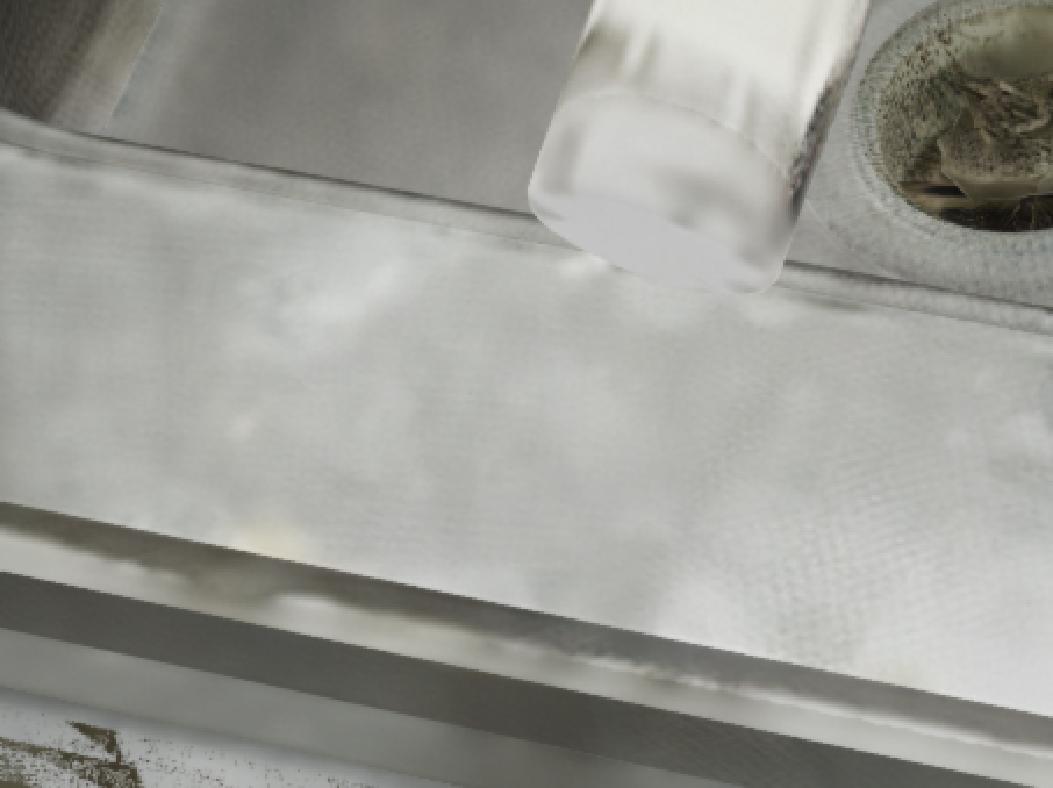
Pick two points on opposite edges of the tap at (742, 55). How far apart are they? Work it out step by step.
Actual span ≈ 3.3 cm
Edges: (590, 3), (845, 91)
Span in pixels = √((845 - 590)² + (91 - 3)²) = 270 px
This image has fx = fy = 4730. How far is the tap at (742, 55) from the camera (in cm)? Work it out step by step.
Distance from the camera = focal length × actual span / span in pixels = 4730 × 3.3 / 270 = 57.8 cm
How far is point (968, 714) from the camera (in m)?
0.664
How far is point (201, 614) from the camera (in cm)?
72.2
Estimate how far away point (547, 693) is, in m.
0.708
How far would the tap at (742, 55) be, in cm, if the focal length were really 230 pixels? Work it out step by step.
Distance from the camera = focal length × actual span / span in pixels = 230 × 3.3 / 270 = 2.8 cm
